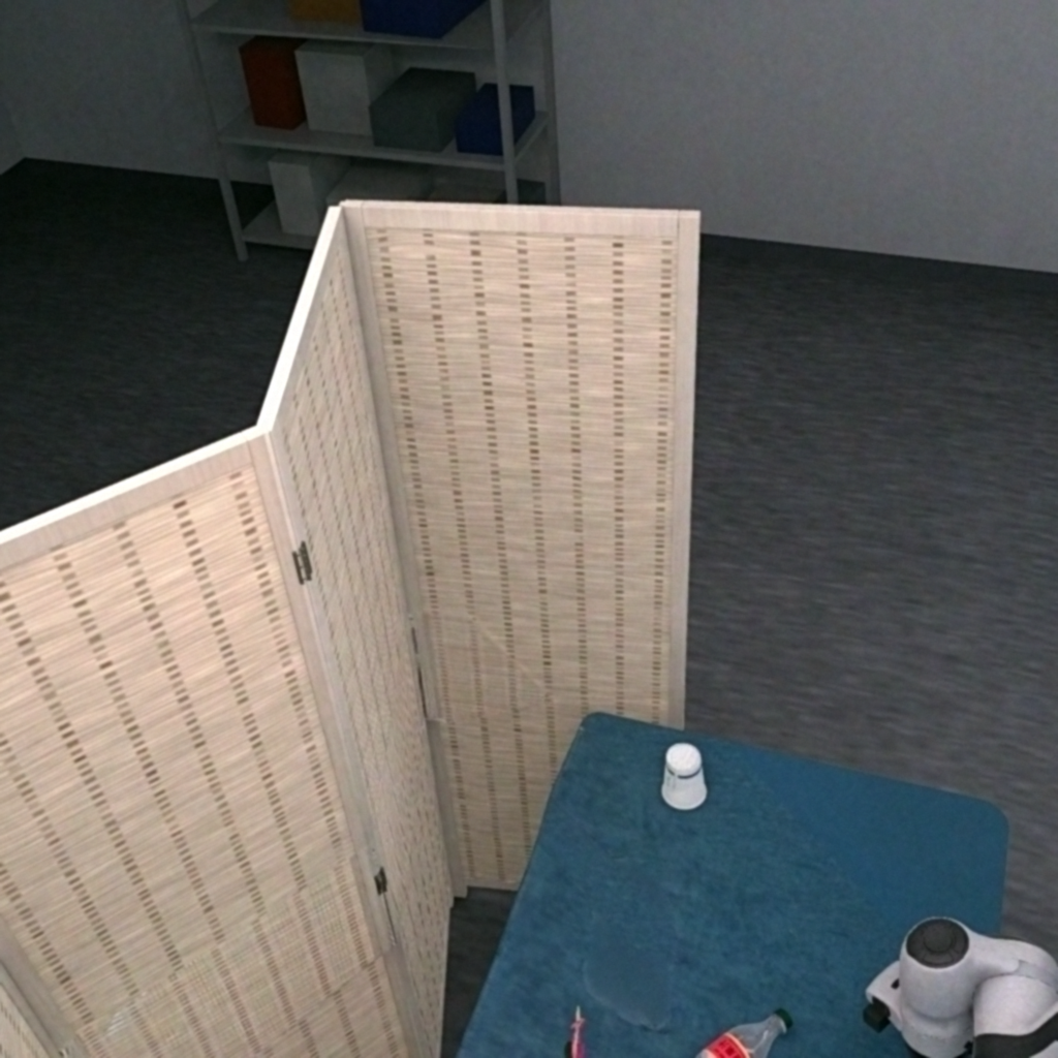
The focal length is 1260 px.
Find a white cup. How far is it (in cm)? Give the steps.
Position in the image: (680, 767)
Edges: (684, 743), (684, 808)
Size in pixels = 808 - 743 = 65 px
Actual size ~ 11.0 cm
Distance = focal length * actual size / size in pixels = 1260 * 11.0 / 65 = 213.2 cm
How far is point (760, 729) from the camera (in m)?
3.18
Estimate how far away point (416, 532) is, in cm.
213.8
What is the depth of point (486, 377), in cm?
189.5
